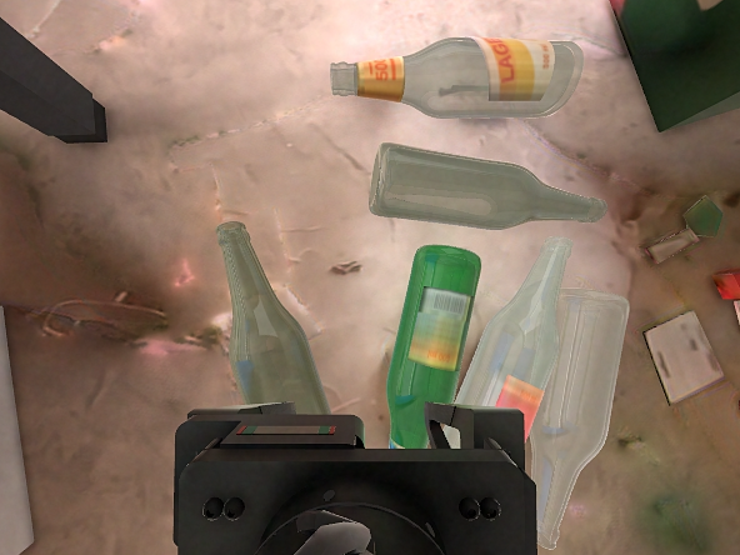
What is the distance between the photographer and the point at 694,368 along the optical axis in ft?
1.134

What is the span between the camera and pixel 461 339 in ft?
0.787

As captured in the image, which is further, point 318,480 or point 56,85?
point 56,85

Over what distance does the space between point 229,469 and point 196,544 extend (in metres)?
0.024

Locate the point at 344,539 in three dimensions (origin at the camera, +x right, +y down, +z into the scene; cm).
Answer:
(-0.3, 3.2, 3.0)

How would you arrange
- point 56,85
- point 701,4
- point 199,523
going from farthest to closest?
point 701,4 > point 56,85 > point 199,523

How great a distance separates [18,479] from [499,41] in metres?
0.643

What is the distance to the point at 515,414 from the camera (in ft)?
0.328

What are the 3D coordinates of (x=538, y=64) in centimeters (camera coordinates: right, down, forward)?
(17.6, -22.3, 27.6)

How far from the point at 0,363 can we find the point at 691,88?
832 millimetres

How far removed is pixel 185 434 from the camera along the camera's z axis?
92 millimetres

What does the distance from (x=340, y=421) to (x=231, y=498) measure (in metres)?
0.038

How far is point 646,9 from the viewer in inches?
13.87

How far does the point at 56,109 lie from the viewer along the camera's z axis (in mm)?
220

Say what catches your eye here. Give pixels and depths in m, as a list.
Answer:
- green scrap (700, 215): 0.357 m
- clear bottle (529, 66): 0.275 m
- green bottle (445, 335): 0.233 m

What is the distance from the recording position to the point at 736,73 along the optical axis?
30.2cm

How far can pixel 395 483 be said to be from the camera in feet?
0.237

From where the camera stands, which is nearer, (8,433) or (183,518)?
(183,518)
